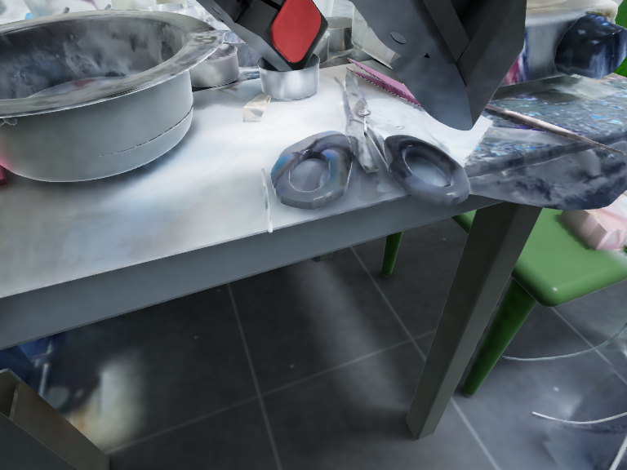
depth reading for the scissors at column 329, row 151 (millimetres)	190
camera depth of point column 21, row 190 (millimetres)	183
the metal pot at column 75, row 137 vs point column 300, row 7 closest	metal pot at column 75, row 137
